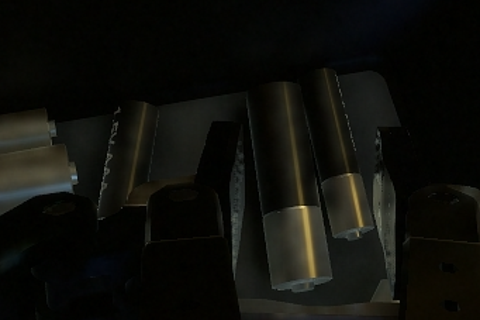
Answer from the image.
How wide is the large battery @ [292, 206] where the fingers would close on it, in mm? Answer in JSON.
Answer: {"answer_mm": 14}
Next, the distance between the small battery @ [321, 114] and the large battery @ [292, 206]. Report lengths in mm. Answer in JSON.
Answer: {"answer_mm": 27}
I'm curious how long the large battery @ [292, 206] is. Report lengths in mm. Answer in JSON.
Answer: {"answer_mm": 49}
